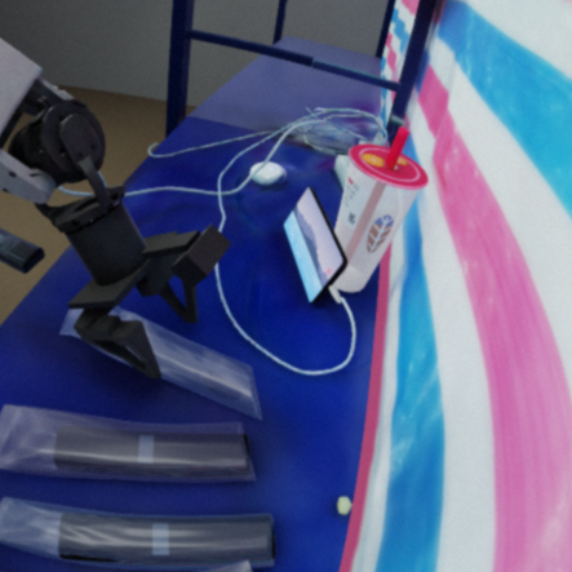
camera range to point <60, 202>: 174.9 cm
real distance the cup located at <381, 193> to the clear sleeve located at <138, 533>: 38.5 cm
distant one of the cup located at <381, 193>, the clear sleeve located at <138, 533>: the cup
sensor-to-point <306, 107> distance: 101.1 cm
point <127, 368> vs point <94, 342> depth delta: 5.8 cm
